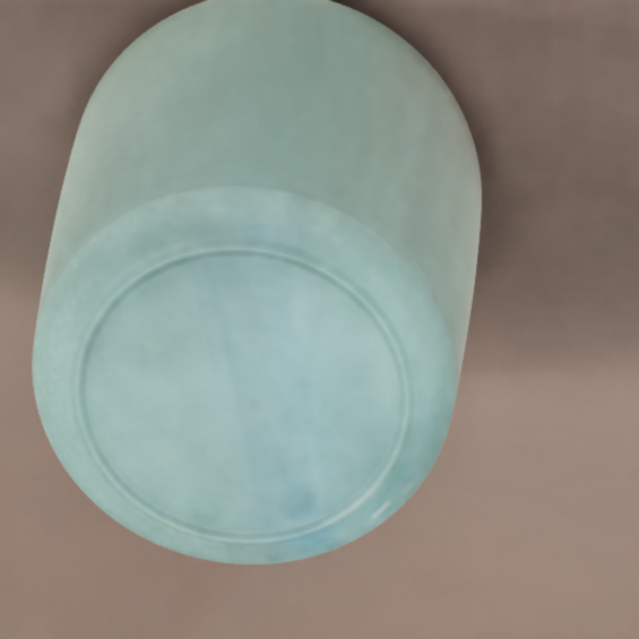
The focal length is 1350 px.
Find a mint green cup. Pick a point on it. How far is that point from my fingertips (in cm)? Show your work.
Where the fingertips would meet: pixel (340, 626), depth ≈ 13.0 cm
Mint green cup: pixel (339, 178), depth ≈ 18.1 cm
Forward = object depth − fingertip depth = 18.1 − 13.0 = 5.1 cm
Right of the fingertips ≈ -0.4 cm
Down from the fingertips ≈ -5.3 cm
Straight-line distance = √(forward² + right² + down²) = √(5.1² + (-0.4)² + (-5.3)²) = 7.4 cm
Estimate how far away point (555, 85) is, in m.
0.248
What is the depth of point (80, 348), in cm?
17.6
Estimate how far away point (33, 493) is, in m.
0.283
